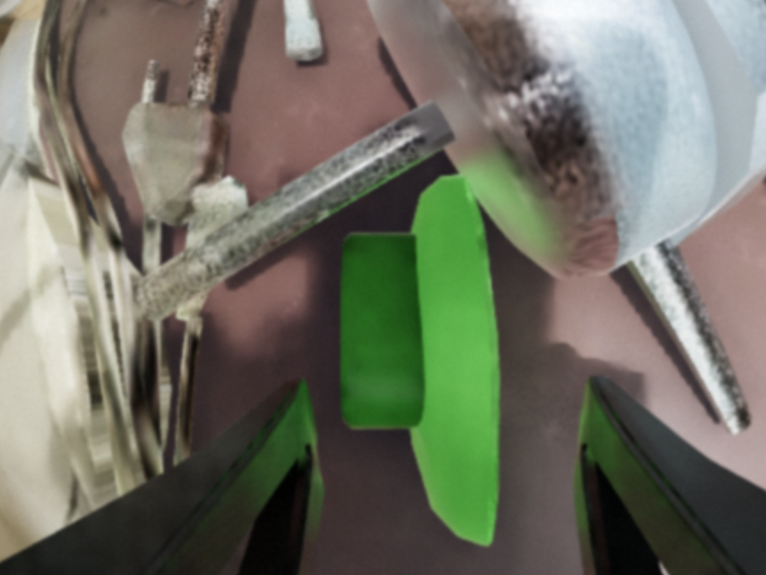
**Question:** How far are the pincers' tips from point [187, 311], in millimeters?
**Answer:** Distance is 81 mm.

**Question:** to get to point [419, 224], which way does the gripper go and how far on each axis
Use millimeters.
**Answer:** To get to point [419, 224]: 5 mm left, 20 mm up and 36 mm forward.

